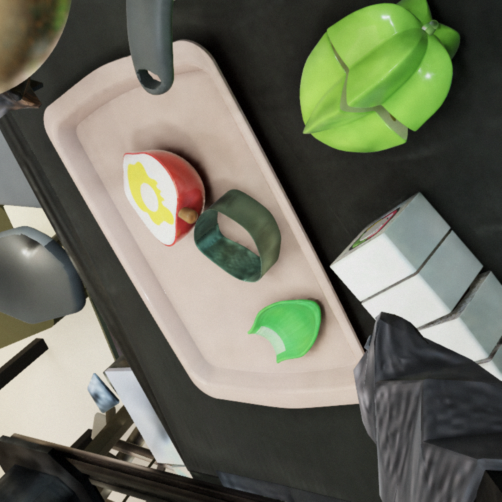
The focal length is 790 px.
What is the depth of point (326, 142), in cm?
34.0
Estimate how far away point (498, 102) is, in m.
0.308
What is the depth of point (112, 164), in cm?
47.7
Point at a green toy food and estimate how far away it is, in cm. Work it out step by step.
Pixel: (407, 42)
Opposite edges: (384, 3), (419, 127)
Size in the image = √((419 - 384)² + (127 - 3)²) = 129 px
Actual size ≈ 4.8 cm
Distance from the camera = focal length · actual size / size in the image = 790 · 4.8 / 129 = 29.4 cm
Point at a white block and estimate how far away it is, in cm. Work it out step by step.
Pixel: (397, 232)
Opposite edges: (347, 286), (435, 210)
Size in the image = √((435 - 347)² + (286 - 210)²) = 116 px
Actual size ≈ 5.1 cm
Distance from the camera = focal length · actual size / size in the image = 790 · 5.1 / 116 = 34.7 cm
